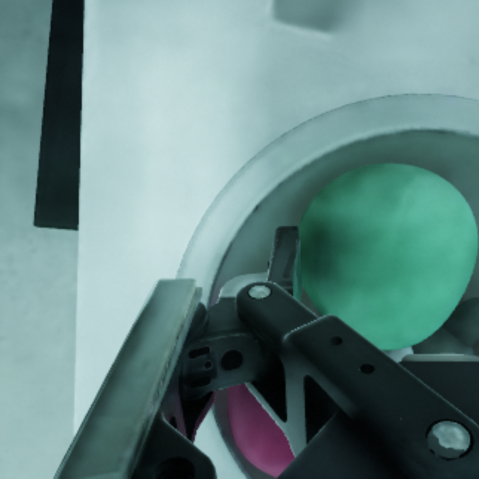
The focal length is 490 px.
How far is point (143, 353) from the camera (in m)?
0.091
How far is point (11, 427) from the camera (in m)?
0.587
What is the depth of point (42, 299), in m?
0.585
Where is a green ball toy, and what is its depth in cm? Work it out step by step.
Position in the image: (383, 246)
Edges: (309, 203), (463, 294)
Apparent size = √((463 − 309)² + (294 − 203)²) = 179 px
Actual size ≈ 5.9 cm
Depth = focal length × actual size ÷ apparent size = 490 × 5.9 ÷ 179 = 16.2 cm
